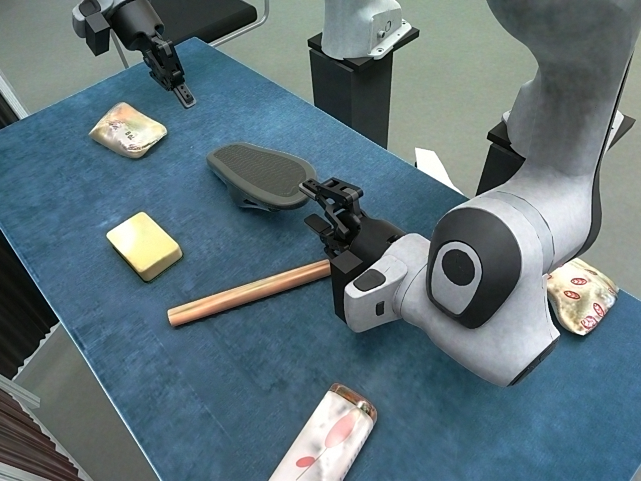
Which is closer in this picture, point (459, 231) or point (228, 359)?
point (459, 231)

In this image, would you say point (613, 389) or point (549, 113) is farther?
point (613, 389)

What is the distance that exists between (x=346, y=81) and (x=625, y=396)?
0.797 meters

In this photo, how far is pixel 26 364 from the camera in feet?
4.124

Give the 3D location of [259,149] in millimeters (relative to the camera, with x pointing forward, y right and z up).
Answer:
(774, -105, 157)

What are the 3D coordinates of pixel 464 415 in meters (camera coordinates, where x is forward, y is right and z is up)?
(0.532, 0.171, -0.207)

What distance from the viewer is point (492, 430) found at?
0.520m

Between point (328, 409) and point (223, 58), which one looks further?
point (223, 58)

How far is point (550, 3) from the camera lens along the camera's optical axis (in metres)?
0.272

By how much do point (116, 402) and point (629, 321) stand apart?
2.203 feet

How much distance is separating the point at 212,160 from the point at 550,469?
65.5 cm

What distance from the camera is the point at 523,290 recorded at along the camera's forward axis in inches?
14.54

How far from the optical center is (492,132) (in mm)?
816

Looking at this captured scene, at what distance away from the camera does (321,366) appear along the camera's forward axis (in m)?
0.581

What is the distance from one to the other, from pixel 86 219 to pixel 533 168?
69.8 centimetres

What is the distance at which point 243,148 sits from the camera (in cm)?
79.3

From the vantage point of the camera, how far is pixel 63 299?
67.1 cm

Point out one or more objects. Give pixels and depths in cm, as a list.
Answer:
- bottle (315, 451): 46.3 cm
- stick (227, 296): 62.7 cm
- dark grey slipper (282, 180): 66.4 cm
- yellow sponge (151, 256): 67.2 cm
